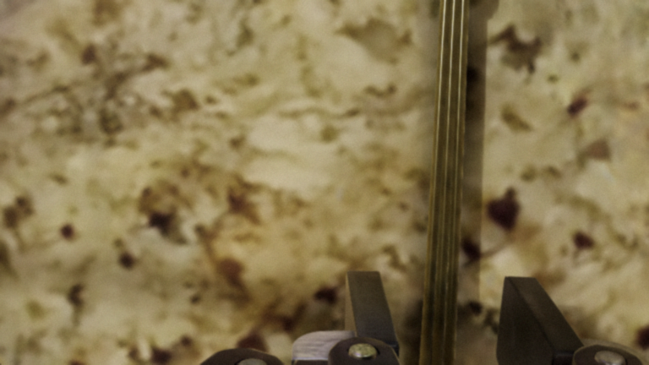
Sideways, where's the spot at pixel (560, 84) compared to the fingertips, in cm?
3.7 right

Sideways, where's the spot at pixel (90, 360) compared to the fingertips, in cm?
9.0 left

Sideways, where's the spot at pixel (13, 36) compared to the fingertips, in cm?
11.0 left

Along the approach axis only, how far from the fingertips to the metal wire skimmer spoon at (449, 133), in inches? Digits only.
1.1

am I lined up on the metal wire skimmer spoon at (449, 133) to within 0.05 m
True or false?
true

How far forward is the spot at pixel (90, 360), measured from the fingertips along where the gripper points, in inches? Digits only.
0.9

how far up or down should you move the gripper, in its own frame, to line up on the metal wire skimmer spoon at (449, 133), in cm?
3.7 up

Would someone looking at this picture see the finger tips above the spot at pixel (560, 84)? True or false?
false

